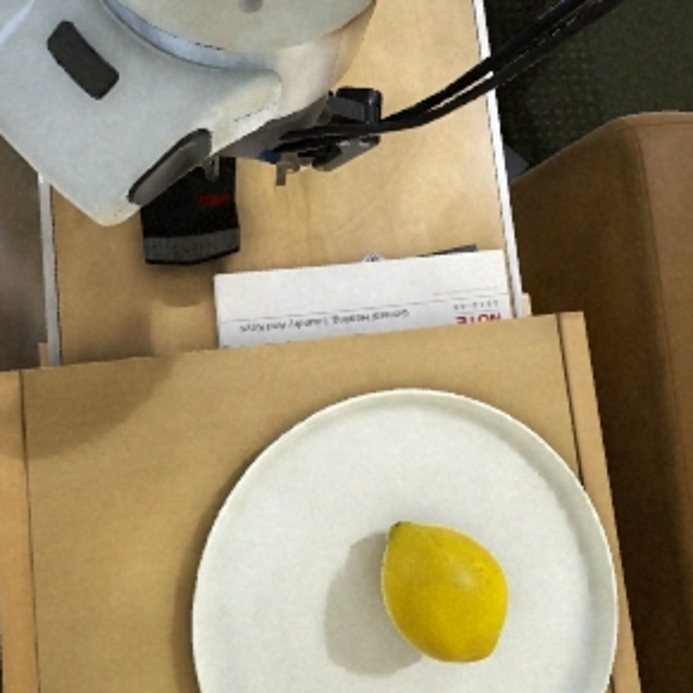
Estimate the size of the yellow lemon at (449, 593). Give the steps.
Actual size ~ 6.7 cm
Edges: (381, 588), (506, 599)
Apparent size = sqrt((506 - 381)**2 + (599 - 588)**2) = 125 px
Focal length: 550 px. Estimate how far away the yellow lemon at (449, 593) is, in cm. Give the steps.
Depth = focal length * actual size / apparent size = 550 * 6.7 / 125 = 29.5 cm
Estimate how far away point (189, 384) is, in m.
0.35
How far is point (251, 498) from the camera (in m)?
0.34
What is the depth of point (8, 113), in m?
0.15
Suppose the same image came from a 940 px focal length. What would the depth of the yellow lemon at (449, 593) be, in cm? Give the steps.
Depth = focal length * actual size / apparent size = 940 * 6.7 / 125 = 50.4 cm
